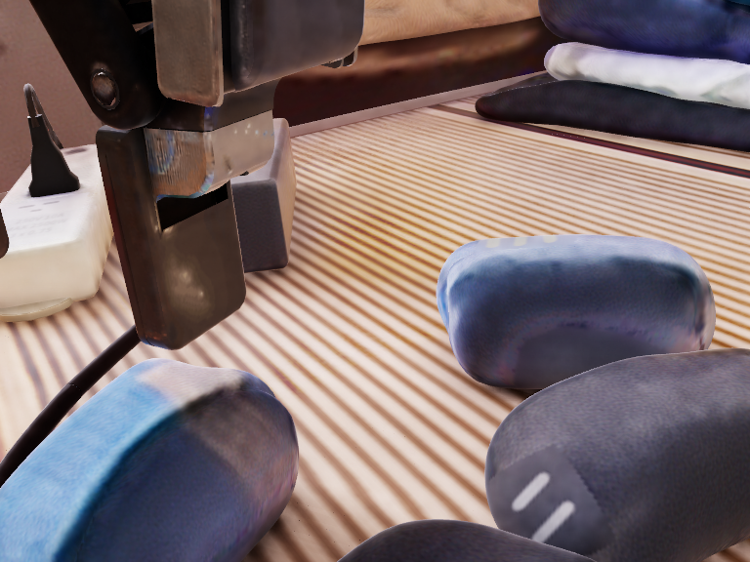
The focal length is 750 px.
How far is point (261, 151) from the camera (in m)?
0.12
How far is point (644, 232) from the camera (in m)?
0.36
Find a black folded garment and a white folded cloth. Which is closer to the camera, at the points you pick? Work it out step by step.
Black folded garment: pixel (521, 104), depth ≈ 56.3 cm
White folded cloth: pixel (704, 82), depth ≈ 47.0 cm
Depths: 47.0 < 56.3
Answer: white folded cloth
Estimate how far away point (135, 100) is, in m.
0.10
